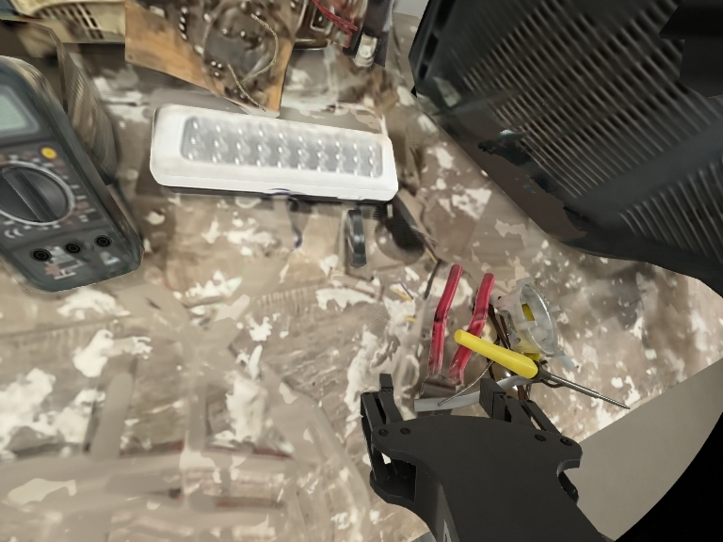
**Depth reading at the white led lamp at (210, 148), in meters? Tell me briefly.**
Looks like 0.271 metres.

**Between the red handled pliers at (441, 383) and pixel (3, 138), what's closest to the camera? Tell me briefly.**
That would be pixel (3, 138).

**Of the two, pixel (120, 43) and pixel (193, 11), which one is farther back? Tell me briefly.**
Pixel (120, 43) is deeper.

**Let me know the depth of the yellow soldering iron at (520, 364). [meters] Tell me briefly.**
0.295 metres.

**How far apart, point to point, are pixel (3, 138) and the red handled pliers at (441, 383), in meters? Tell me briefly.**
I get 0.388 metres.

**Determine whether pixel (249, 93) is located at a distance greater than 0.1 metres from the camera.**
yep

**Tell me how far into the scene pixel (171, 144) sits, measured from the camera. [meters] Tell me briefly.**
Around 0.260 metres.

